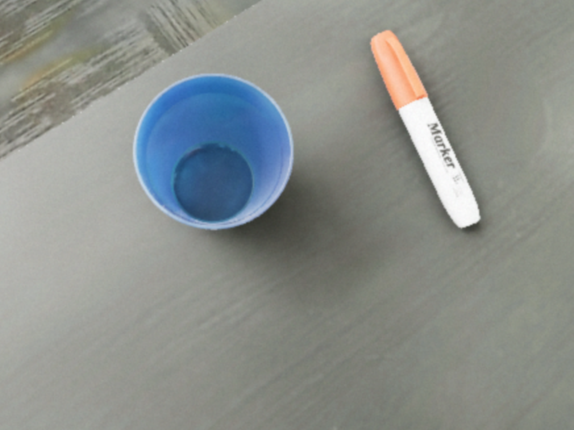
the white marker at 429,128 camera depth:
31.2cm
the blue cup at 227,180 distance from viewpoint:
30.1cm
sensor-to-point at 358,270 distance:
31.0cm
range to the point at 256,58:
31.8cm
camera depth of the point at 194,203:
29.6cm
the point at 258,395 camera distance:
29.1cm
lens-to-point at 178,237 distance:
29.5cm
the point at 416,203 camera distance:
32.2cm
